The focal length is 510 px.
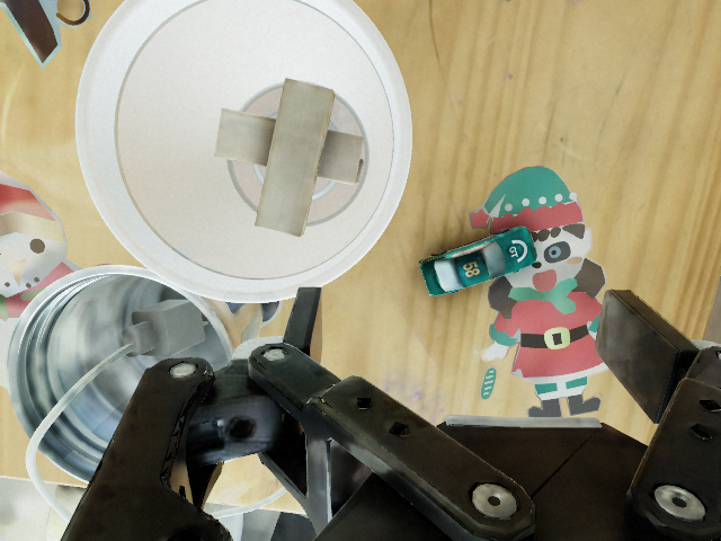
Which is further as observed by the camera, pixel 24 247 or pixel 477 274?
pixel 24 247

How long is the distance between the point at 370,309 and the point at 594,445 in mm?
240

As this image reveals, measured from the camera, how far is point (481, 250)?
0.984ft

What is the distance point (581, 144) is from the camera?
30.7 cm

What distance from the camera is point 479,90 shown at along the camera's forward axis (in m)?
0.30

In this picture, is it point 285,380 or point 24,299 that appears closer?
point 285,380

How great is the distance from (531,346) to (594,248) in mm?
73

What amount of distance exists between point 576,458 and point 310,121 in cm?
20.6

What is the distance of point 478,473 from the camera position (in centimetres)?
7.4

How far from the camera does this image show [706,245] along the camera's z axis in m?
0.32

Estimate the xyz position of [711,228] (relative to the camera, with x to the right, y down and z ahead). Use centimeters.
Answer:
(21.5, -2.6, 31.4)

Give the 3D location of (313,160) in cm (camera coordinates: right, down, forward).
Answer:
(-2.3, -5.5, 25.7)

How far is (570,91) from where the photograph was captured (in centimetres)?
30.2

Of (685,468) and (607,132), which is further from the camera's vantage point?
(607,132)

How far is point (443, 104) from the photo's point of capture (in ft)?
1.00

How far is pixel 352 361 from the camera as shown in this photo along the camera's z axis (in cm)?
33.5

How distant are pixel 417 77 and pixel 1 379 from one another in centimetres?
33.2

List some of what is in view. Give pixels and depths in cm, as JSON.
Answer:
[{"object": "wooden block", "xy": [281, 183], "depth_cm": 26.0}, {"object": "white cable", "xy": [32, 461], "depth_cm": 21.4}, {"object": "green toy car", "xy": [518, 248], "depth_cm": 30.5}, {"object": "charger", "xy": [162, 324], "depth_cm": 28.1}]
